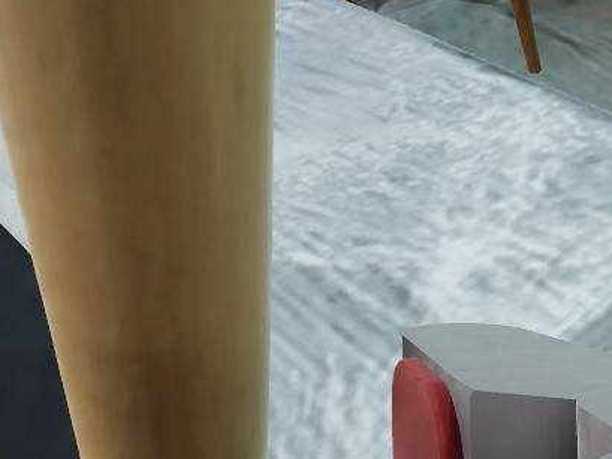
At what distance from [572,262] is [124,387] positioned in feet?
1.11

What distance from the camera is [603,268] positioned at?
442mm

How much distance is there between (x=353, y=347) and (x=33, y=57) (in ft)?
1.16

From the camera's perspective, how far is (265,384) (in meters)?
0.17

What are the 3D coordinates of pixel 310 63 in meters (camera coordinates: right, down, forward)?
(0.003, -0.113, 0.621)

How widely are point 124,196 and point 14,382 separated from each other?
0.31 m

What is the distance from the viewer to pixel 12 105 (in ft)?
0.36

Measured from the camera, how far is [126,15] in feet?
0.31

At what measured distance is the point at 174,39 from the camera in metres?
0.10

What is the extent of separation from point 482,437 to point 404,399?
24mm

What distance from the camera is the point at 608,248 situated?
1.474 feet

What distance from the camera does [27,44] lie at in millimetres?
98

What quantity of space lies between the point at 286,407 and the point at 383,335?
0.06m

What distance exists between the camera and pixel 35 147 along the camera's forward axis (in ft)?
0.36

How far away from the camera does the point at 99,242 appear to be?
120 mm

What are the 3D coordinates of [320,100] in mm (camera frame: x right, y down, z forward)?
(9, -82, 587)

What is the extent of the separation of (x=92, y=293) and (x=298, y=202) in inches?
15.55

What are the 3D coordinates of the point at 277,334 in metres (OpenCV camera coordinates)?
(-0.015, 0.051, 0.456)
